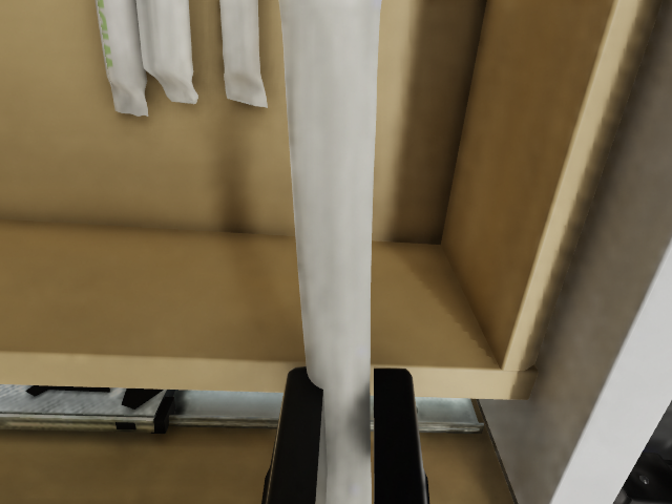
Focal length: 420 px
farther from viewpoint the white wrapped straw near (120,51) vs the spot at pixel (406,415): The white wrapped straw near (120,51)
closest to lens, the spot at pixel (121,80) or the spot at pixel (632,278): The spot at pixel (632,278)
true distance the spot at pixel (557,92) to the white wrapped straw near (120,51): 14.1 centimetres
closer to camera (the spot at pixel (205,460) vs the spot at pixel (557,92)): The spot at pixel (557,92)
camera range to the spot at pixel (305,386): 7.2 centimetres
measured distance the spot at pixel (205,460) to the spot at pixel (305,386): 13.6 centimetres
